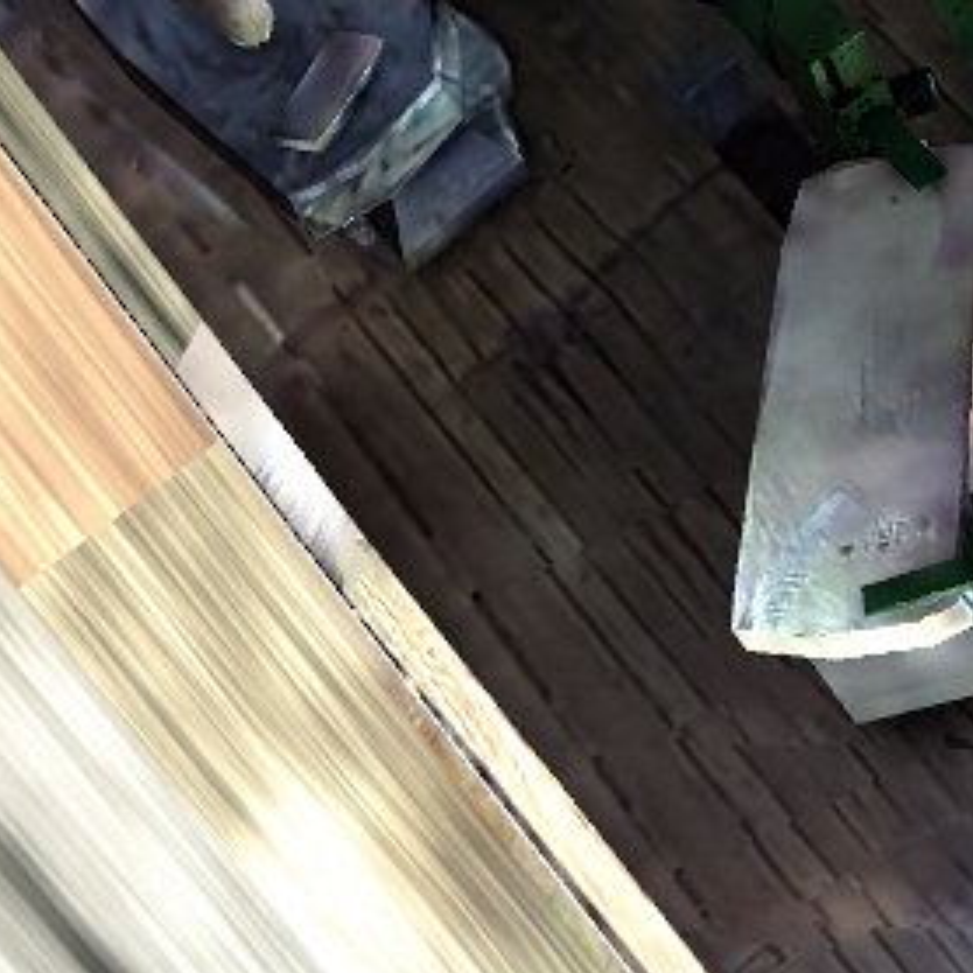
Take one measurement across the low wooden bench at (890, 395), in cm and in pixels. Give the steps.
True size: about 37.1 cm
Endpoints: (880, 717), (898, 171)
Apparent size = sqrt((898 - 880)^2 + (717 - 171)^2) = 546 px
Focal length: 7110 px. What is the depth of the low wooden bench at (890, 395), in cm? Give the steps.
Distance = focal length * true size / apparent size = 7110 * 37.1 / 546 = 483.1 cm
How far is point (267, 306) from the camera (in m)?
5.18
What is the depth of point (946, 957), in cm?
450.1
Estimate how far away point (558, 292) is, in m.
5.05
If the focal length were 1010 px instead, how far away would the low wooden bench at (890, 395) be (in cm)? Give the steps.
Distance = focal length * true size / apparent size = 1010 * 37.1 / 546 = 68.6 cm
